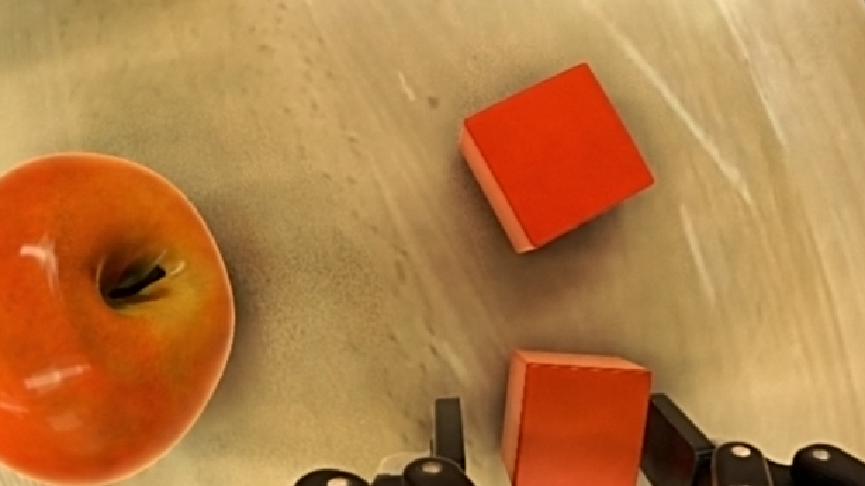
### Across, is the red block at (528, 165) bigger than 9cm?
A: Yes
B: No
B

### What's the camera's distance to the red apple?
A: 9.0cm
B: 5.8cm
A

